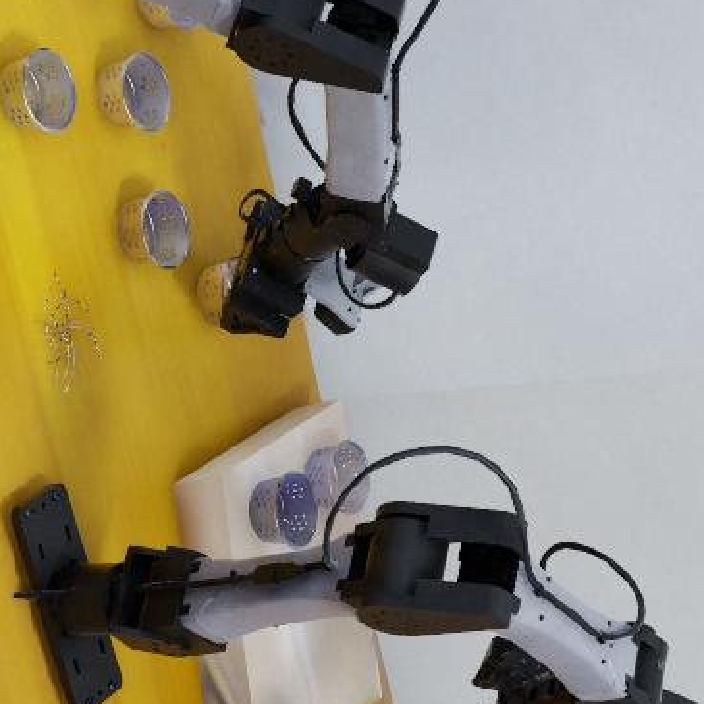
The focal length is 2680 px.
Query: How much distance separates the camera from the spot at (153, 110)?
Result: 2.51 m
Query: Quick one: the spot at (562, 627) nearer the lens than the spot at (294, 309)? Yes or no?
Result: yes
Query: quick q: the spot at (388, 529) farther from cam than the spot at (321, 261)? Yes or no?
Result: no
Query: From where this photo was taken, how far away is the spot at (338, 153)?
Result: 2.30 m
